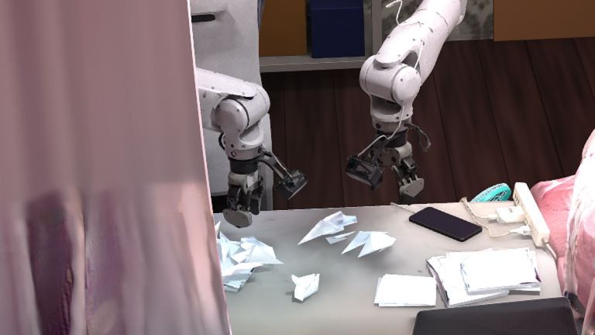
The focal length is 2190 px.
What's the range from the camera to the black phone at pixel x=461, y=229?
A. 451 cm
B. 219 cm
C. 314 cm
A
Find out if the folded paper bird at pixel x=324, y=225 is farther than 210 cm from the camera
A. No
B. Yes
B
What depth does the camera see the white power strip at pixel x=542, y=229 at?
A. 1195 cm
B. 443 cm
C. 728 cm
B
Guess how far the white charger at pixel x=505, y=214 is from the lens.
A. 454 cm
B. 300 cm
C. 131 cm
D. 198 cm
A
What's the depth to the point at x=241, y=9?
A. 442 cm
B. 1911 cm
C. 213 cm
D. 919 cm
A
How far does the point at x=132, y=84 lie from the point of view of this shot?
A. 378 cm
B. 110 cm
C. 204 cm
A
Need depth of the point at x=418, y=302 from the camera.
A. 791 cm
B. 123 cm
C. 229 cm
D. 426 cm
D
